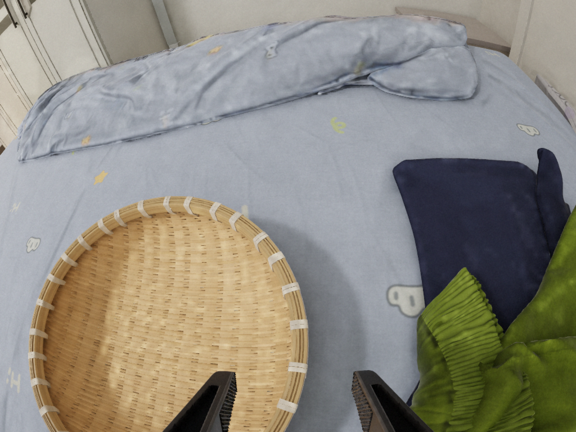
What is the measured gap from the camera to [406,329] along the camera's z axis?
0.233m

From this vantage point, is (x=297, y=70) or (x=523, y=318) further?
(x=297, y=70)

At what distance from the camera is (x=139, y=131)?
1.587 ft

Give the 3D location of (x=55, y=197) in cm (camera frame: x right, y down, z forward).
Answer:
(-47.9, -3.8, 43.8)

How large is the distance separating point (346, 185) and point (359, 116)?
0.156m

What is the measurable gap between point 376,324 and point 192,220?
8.45 inches

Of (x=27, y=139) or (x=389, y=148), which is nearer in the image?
(x=389, y=148)

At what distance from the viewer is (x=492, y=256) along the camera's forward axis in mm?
246

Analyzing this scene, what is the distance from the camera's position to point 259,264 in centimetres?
26.2

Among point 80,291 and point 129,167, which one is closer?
point 80,291

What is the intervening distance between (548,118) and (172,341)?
770 millimetres

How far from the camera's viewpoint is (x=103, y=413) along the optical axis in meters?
0.186

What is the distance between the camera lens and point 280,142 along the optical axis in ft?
1.359

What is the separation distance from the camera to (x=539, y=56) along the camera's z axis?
48.7 centimetres

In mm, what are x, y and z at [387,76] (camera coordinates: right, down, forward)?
(189, -265, 465)

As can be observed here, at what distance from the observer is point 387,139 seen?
1.274 feet

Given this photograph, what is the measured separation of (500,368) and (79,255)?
387 millimetres
